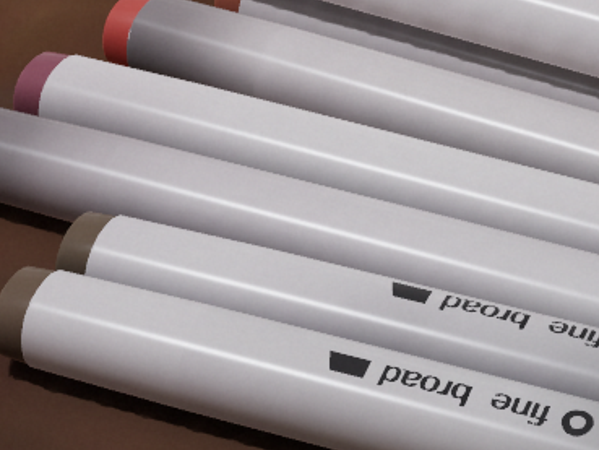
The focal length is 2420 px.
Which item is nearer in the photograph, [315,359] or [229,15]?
[315,359]

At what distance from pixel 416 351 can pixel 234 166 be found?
50mm

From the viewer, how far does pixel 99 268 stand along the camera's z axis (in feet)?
1.187

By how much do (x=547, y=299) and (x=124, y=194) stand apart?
0.227 ft

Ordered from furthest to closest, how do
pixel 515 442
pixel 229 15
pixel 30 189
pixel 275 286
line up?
pixel 229 15, pixel 30 189, pixel 275 286, pixel 515 442

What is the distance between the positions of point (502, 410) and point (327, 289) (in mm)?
36

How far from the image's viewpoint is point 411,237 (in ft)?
1.192

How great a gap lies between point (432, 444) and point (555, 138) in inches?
2.81

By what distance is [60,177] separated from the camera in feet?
1.247

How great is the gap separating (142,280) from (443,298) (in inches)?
1.78

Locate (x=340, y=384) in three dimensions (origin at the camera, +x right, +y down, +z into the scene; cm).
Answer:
(0.6, 2.2, 33.8)

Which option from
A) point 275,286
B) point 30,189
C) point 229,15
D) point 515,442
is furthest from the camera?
point 229,15

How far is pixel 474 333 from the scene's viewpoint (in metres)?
0.345

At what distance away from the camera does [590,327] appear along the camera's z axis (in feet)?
1.139

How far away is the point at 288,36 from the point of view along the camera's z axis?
1.336ft

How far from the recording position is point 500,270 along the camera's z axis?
1.174ft

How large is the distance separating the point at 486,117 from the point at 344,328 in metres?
0.056

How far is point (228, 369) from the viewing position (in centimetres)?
34.2

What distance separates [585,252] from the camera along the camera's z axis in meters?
0.361

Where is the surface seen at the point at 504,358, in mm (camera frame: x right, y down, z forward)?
(29, 19, 343)

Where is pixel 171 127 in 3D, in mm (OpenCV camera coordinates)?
(-21, -16, 390)

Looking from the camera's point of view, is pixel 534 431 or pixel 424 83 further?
pixel 424 83

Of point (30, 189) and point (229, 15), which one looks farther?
point (229, 15)
